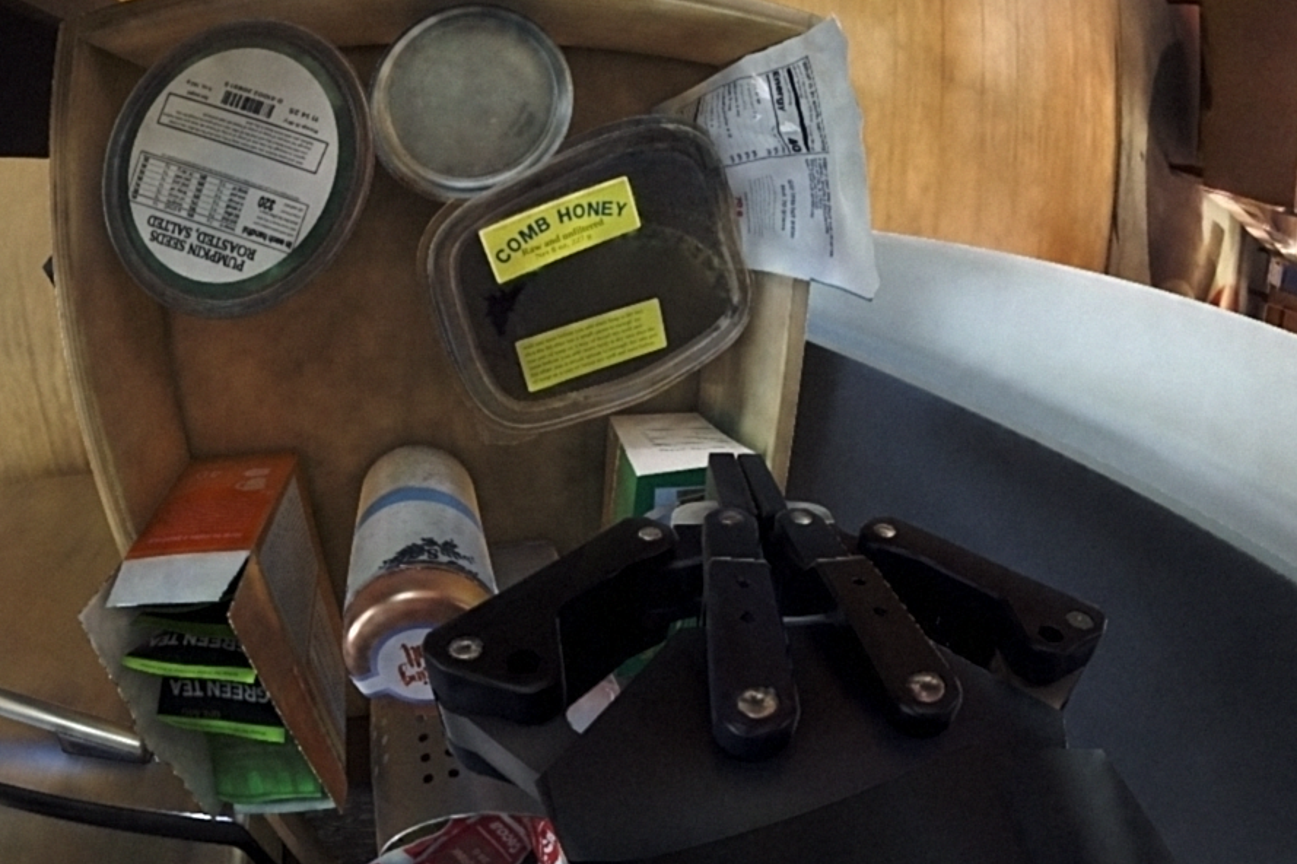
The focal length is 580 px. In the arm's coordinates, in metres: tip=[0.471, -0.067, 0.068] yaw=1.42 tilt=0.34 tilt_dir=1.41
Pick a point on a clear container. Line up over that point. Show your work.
Clear container: pixel (544, 342)
Where the gripper would land: (616, 378)
Error right in the picture ≈ -0.033 m
Error up in the picture ≈ 0.020 m
Picture right, in the arm's axes = (cos(yaw), sin(yaw)) = (cos(1.42), sin(1.42)) = (0.150, 0.989)
Picture up, in the arm's axes = (-sin(yaw), cos(yaw)) = (-0.989, 0.150)
Move = error right × picture right + error up × picture up = -0.033 × (0.150, 0.989) + 0.020 × (-0.989, 0.150) = (-0.025, -0.030) m
Target = tip + move = (0.471, -0.067) + (-0.025, -0.030) = (0.446, -0.097) m
Distance to move = √((-0.025)² + (-0.030)²) = 0.039 m
Already lined up (within 0.02 m)? 0.039 ≥ 0.02, so no
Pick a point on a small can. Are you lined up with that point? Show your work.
Small can: pixel (426, 523)
Where the gripper would land: (616, 378)
Error right in the picture ≈ -0.092 m
Error up in the picture ≈ -0.045 m
Picture right, in the arm's axes = (cos(yaw), sin(yaw)) = (cos(1.42), sin(1.42)) = (0.150, 0.989)
Picture up, in the arm's axes = (-sin(yaw), cos(yaw)) = (-0.989, 0.150)
Move = error right × picture right + error up × picture up = -0.092 × (0.150, 0.989) + (-0.045) × (-0.989, 0.150) = (0.031, -0.098) m
Target = tip + move = (0.471, -0.067) + (0.031, -0.098) = (0.502, -0.165) m
Distance to move = √(0.031² + (-0.098)²) = 0.103 m
Lined up (within 0.02 m)? 0.103 ≥ 0.02, so no
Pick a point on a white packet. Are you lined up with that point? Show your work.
White packet: pixel (768, 98)
Where the gripper would land: (616, 378)
Error right in the picture ≈ 0.052 m
Error up in the picture ≈ 0.128 m
Picture right, in the arm's axes = (cos(yaw), sin(yaw)) = (cos(1.42), sin(1.42)) = (0.150, 0.989)
Picture up, in the arm's axes = (-sin(yaw), cos(yaw)) = (-0.989, 0.150)
Move = error right × picture right + error up × picture up = 0.052 × (0.150, 0.989) + 0.128 × (-0.989, 0.150) = (-0.119, 0.071) m
Target = tip + move = (0.471, -0.067) + (-0.119, 0.071) = (0.352, 0.004) m
Distance to move = √((-0.119)² + 0.071²) = 0.139 m
Lined up (within 0.02 m)? 0.139 ≥ 0.02, so no
